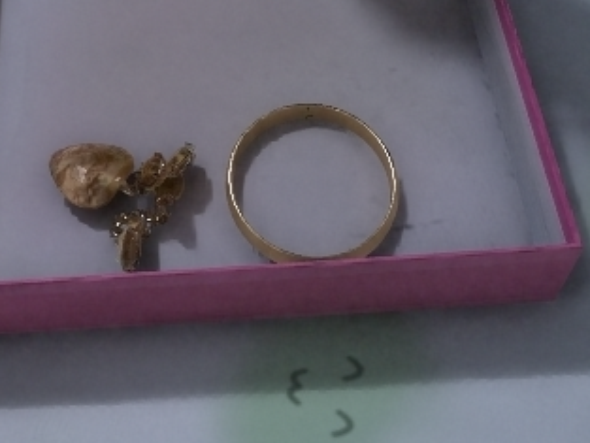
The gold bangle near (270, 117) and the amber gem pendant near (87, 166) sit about 2.6 inches from each other.
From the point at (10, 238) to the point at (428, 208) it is 5.4 inches.
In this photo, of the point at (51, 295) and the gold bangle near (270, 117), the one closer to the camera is the point at (51, 295).
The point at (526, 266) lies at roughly 12.7 inches from the camera.
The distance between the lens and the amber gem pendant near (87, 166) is 13.7 inches.
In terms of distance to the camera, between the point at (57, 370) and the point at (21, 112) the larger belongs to the point at (21, 112).
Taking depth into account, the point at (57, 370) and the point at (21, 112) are 4.0 inches apart.
